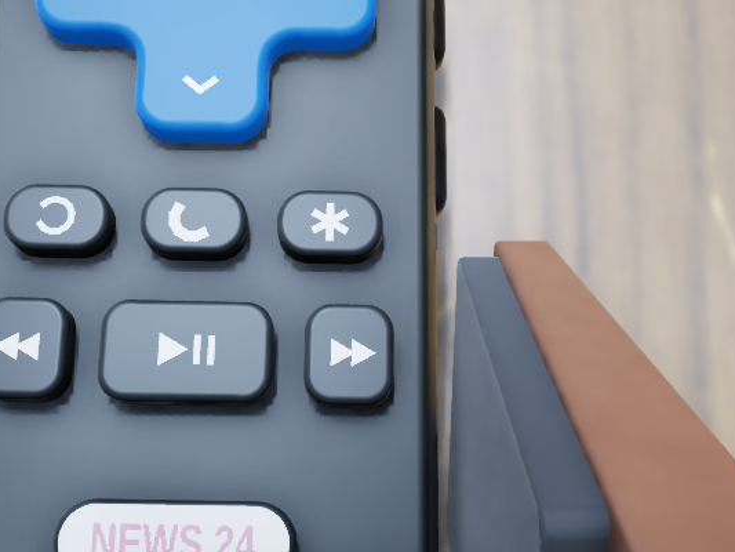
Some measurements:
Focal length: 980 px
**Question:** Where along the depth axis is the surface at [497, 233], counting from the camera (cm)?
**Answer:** Somewhere near 11.6 centimeters.

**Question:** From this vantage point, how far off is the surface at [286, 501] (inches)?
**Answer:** Its depth is about 3.0 inches.

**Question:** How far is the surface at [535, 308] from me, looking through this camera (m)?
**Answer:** The camera is 0.063 meters from the surface at [535, 308].

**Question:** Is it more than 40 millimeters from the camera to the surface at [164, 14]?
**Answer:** Yes

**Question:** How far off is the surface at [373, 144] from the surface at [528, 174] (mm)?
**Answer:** Just about 39 millimeters.

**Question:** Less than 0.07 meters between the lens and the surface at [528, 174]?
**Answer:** No

